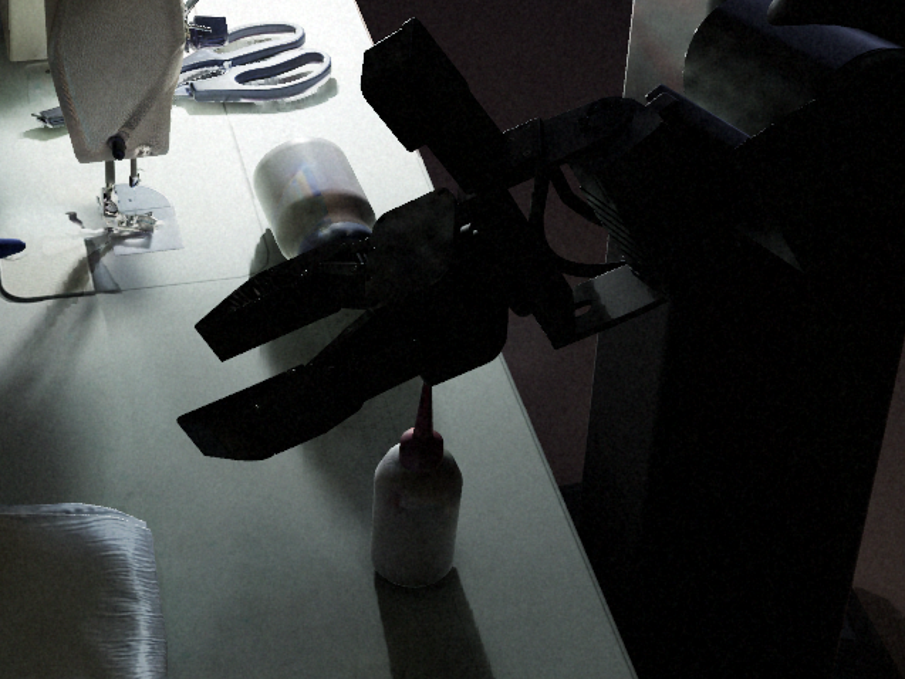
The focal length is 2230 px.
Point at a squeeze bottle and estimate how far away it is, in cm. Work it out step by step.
Position in the image: (407, 556)
Endpoints: (372, 513), (458, 519)
Apparent span = √((458 - 372)² + (519 - 513)²) = 86 px
True span ≈ 4.6 cm
Depth = focal length × true span / apparent span = 2230 × 4.6 / 86 = 119.3 cm
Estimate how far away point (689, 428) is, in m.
1.583
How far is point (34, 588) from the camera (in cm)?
116.1
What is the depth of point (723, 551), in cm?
166.5
